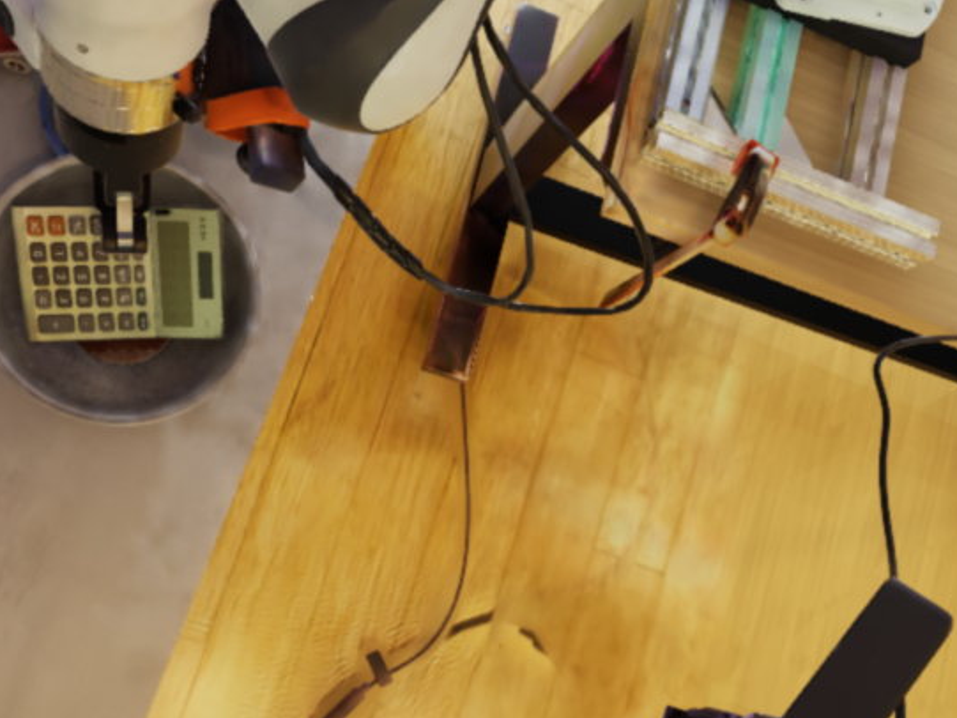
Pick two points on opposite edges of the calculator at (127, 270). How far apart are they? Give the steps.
Real span: about 14.3 cm
Endpoints: (19, 273), (226, 269)
Span in pixels = sqrt((226 - 19)^2 + (273 - 269)^2) = 207 px
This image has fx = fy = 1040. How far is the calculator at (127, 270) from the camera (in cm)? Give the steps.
Depth = focal length * real span / span in pixels = 1040 * 14.3 / 207 = 71.8 cm
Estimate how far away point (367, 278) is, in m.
1.667
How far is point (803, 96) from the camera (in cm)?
98.4
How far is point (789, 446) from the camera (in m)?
1.855
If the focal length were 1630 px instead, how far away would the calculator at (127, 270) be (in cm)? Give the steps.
Depth = focal length * real span / span in pixels = 1630 * 14.3 / 207 = 112.6 cm
